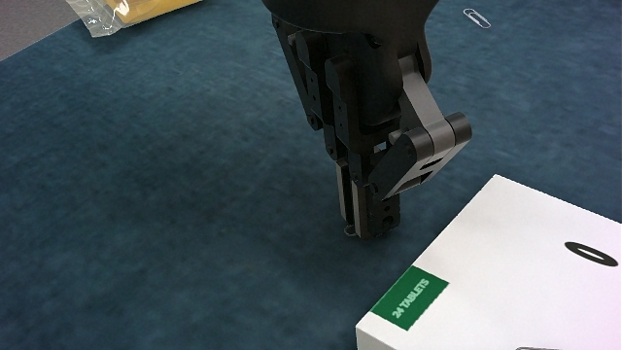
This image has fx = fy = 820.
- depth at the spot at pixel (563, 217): 0.364 meters.
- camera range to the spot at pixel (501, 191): 0.380 meters.
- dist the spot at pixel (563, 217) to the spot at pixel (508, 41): 0.185 meters.
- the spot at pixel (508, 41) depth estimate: 0.517 meters.
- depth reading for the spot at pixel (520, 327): 0.320 meters.
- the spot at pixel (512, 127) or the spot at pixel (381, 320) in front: The spot at pixel (381, 320).
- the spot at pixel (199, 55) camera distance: 0.540 meters.
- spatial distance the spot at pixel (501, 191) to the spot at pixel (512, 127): 0.081 meters.
